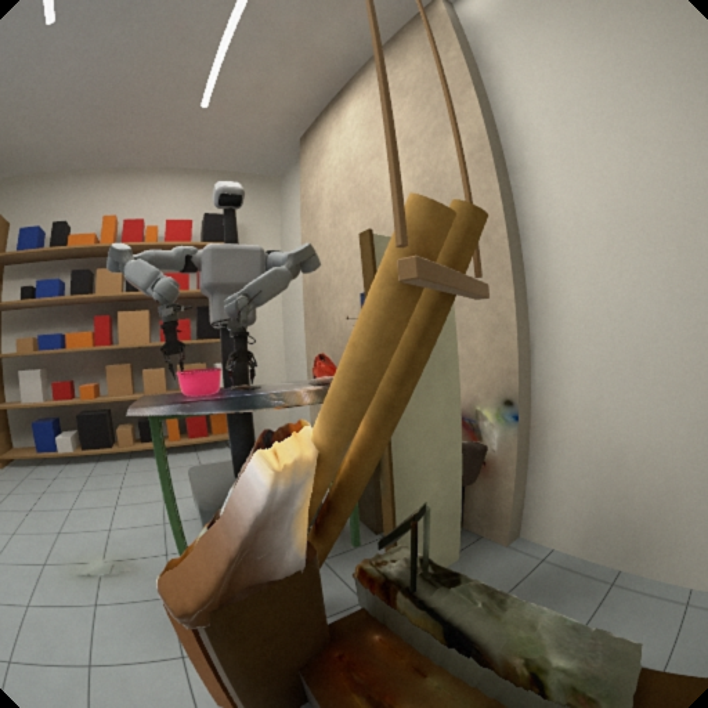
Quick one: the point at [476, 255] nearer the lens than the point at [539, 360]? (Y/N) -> Y
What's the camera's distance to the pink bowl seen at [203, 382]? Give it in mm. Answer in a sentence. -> From the lens, the pink bowl seen at [203, 382] is about 1045 millimeters away.
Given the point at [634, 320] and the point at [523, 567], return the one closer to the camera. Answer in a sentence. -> Measured from the camera, the closer of the point at [634, 320] and the point at [523, 567] is the point at [634, 320].
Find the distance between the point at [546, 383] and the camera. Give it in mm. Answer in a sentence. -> From the viewpoint of this photo, the point at [546, 383] is 1110 millimeters away.
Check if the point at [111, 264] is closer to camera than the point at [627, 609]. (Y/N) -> N
